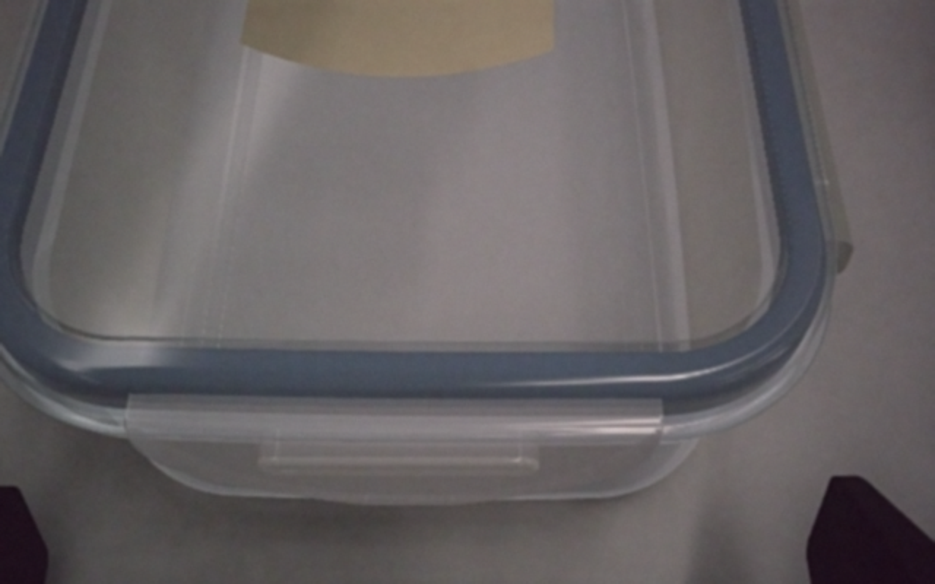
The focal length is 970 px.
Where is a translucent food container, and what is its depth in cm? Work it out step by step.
Position in the image: (443, 469)
Endpoints: (257, 466), (539, 466)
Span in pixels = 539 − 257 = 282 px
Actual span ≈ 2.8 cm
Depth = focal length × actual span / span in pixels = 970 × 2.8 / 282 = 9.6 cm
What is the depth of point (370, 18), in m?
0.113
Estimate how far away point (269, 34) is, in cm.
11.3
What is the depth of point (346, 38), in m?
0.112
